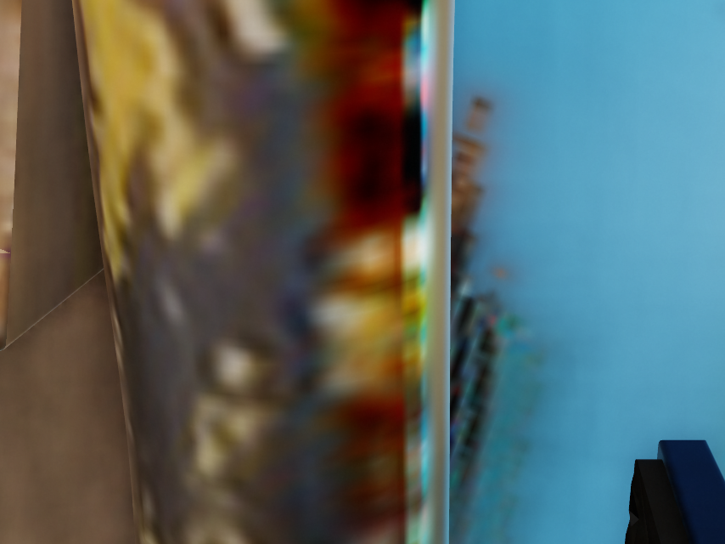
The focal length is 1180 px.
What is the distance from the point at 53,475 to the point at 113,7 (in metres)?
0.061

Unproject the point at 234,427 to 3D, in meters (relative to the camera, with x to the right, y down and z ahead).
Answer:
(-0.008, 0.010, 0.077)

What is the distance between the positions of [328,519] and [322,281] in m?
0.017

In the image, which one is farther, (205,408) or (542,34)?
(542,34)

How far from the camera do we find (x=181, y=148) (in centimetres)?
7.0

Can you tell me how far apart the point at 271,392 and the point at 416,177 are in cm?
1.6

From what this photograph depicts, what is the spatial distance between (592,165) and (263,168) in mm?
57

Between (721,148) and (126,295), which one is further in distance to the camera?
(721,148)

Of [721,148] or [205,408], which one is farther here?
[721,148]

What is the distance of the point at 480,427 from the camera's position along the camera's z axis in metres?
0.129

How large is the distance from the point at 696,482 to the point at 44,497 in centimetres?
6.4

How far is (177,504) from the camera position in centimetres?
8.2

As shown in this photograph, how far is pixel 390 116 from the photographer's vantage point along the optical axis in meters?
0.070

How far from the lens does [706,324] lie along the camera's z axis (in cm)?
11.9

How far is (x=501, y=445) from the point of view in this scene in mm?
129

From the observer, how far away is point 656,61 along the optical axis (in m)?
0.113

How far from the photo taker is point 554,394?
126 mm

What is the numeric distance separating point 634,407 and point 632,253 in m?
0.017

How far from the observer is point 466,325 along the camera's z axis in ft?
0.413

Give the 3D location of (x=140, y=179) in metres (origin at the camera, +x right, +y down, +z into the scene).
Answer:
(-0.013, -0.006, 0.072)

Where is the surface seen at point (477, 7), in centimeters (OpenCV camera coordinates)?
(1.1, -2.6, 11.6)
